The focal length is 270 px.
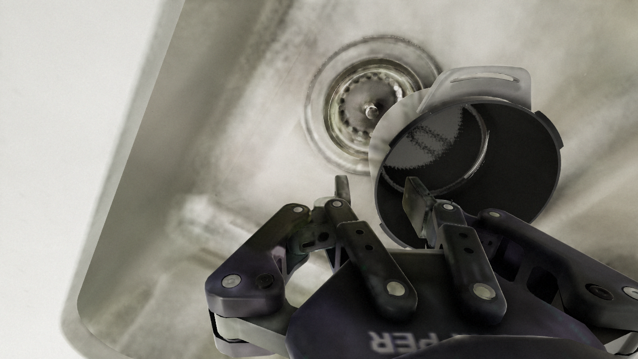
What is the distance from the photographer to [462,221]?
0.115 metres

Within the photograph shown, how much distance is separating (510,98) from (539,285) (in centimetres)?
10.1

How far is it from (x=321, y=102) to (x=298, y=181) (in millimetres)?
79

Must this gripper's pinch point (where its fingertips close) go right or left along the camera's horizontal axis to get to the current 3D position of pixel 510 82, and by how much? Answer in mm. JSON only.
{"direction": "right", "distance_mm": 69}

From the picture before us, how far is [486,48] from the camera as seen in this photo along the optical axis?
20.1 centimetres

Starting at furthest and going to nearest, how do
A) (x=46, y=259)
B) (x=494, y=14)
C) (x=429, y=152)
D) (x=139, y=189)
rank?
(x=429, y=152) → (x=494, y=14) → (x=139, y=189) → (x=46, y=259)

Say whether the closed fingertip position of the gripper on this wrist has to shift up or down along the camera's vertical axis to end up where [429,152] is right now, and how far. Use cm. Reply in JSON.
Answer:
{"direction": "up", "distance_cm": 3.0}

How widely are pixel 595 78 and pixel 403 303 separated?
25.9 centimetres

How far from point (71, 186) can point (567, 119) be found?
324 mm

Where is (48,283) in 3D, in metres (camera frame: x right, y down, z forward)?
(-0.122, 0.047, 0.122)

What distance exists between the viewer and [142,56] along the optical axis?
7.4 centimetres

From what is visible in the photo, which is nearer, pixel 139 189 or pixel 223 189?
pixel 139 189

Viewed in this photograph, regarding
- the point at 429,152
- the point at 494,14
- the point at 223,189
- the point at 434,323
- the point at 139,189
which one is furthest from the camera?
the point at 223,189

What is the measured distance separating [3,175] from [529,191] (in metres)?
0.273

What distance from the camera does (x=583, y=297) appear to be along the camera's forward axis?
79 millimetres

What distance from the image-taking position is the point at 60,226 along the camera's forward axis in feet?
0.344

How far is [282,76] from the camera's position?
0.705ft

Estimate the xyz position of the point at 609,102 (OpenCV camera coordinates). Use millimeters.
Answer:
(230, -61, 214)

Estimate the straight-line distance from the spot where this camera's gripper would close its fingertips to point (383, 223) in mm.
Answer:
31

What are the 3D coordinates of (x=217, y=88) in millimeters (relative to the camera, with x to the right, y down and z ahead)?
(-72, -64, 190)

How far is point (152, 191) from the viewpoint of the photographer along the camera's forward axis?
0.186m

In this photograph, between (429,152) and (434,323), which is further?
(429,152)

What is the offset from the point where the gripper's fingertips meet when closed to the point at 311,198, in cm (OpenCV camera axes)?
(-4.3, 1.4, 9.8)

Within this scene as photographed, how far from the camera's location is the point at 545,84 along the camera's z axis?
0.211 metres

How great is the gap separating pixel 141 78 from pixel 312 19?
15.3cm

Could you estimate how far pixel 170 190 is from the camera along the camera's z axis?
0.237 m

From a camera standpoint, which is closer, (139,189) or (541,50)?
(139,189)
